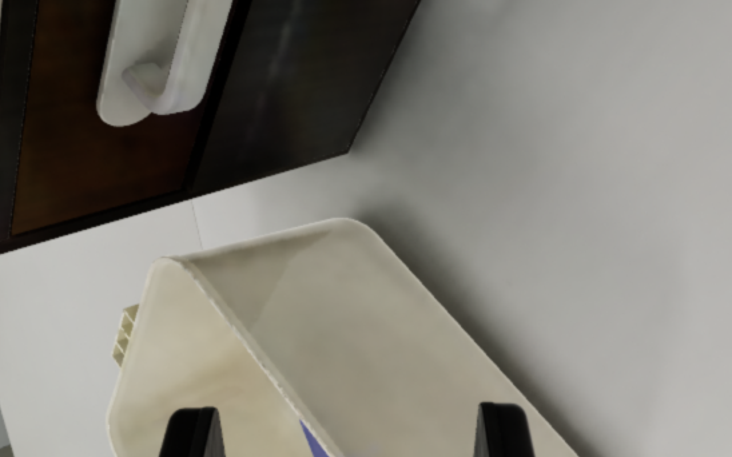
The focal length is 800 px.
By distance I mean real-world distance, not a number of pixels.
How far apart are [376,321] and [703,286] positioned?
0.497 feet

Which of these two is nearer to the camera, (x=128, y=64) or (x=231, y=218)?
(x=128, y=64)

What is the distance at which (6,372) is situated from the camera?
3.389ft

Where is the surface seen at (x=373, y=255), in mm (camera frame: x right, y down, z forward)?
(4, 15, 432)

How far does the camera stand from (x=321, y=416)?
342 millimetres

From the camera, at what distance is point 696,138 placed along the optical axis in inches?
12.72

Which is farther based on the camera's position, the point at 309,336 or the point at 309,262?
the point at 309,262

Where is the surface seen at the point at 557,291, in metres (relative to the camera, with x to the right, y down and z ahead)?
(0.094, 0.031, 0.392)

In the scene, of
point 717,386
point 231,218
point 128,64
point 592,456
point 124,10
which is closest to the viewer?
point 124,10

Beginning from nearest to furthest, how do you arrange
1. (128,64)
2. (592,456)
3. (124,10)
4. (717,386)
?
(124,10)
(128,64)
(717,386)
(592,456)

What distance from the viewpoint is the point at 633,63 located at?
1.093ft

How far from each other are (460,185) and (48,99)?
209 mm

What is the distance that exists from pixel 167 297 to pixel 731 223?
0.273m

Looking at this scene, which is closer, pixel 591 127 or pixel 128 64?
pixel 128 64

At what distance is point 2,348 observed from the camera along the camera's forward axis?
101.8 centimetres

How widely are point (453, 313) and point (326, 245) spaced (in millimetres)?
83

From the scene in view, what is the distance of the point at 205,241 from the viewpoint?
0.607m

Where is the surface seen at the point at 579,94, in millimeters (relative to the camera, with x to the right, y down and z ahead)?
(95, -60, 355)

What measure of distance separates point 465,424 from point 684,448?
3.95 inches

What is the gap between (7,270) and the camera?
36.54 inches

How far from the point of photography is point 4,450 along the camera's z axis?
1.122 meters

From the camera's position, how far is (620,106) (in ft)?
1.123

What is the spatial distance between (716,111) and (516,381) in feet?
0.589
